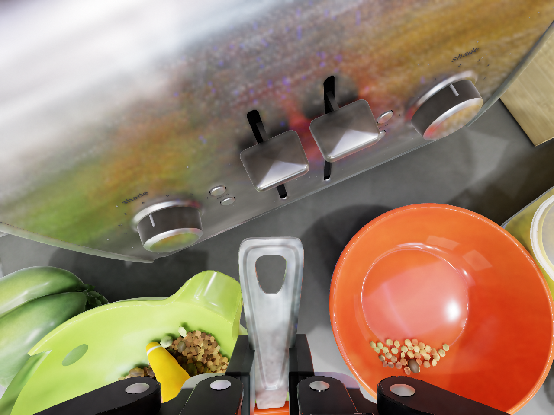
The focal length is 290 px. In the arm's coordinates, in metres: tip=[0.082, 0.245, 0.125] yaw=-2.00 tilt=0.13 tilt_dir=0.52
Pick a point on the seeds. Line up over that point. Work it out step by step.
Seeds: at (416, 368)
Where the gripper would land: (291, 307)
Offset right in the image ≈ 0.092 m
Offset up in the image ≈ -0.038 m
Image right, in the arm's axes = (cos(yaw), sin(yaw)) = (cos(-2.00), sin(-2.00)) = (-0.416, -0.909)
Image up, in the arm's axes = (-sin(yaw), cos(yaw)) = (0.909, -0.416)
Move = offset right * image right + offset up * image up = 0.092 * (-0.416, -0.909) + (-0.038) * (0.909, -0.416) = (-0.073, -0.068) m
Goal = tip + move = (0.082, 0.245) + (-0.073, -0.068) = (0.009, 0.177) m
Length of the move = sqrt((-0.073)^2 + (-0.068)^2) = 0.100 m
Lined up before the move (within 0.02 m)? 0.100 >= 0.02, so no
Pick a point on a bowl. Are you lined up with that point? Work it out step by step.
Bowl: at (500, 285)
Where the gripper would land: (291, 307)
Offset right in the image ≈ 0.154 m
Offset up in the image ≈ 0.022 m
Image right, in the arm's axes = (cos(yaw), sin(yaw)) = (cos(-2.00), sin(-2.00)) = (-0.416, -0.909)
Image up, in the arm's axes = (-sin(yaw), cos(yaw)) = (0.909, -0.416)
Move = offset right * image right + offset up * image up = 0.154 * (-0.416, -0.909) + 0.022 * (0.909, -0.416) = (-0.044, -0.149) m
Goal = tip + move = (0.082, 0.245) + (-0.044, -0.149) = (0.038, 0.096) m
Length of the move = sqrt((-0.044)^2 + (-0.149)^2) = 0.155 m
Lined up (within 0.02 m)? 0.155 >= 0.02, so no
